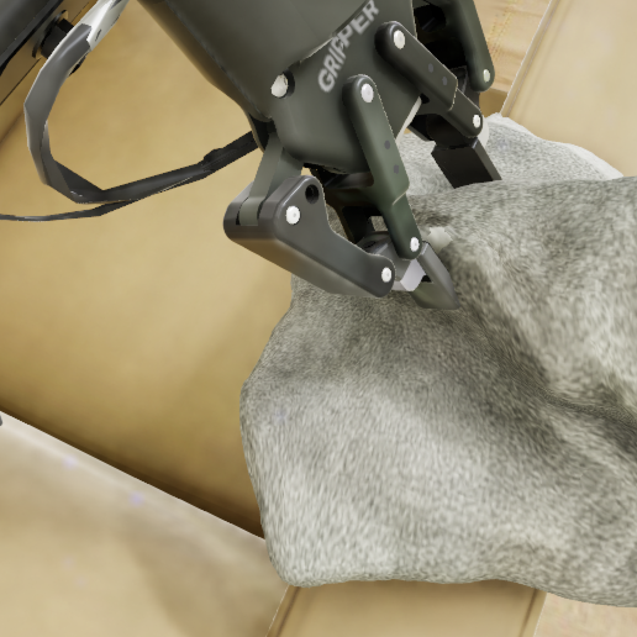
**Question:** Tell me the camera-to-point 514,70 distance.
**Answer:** 129.3 centimeters

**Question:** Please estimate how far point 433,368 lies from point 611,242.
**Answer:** 9.6 centimeters

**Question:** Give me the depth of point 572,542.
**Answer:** 25.1 centimeters

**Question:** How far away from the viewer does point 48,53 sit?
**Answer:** 23.8 centimeters

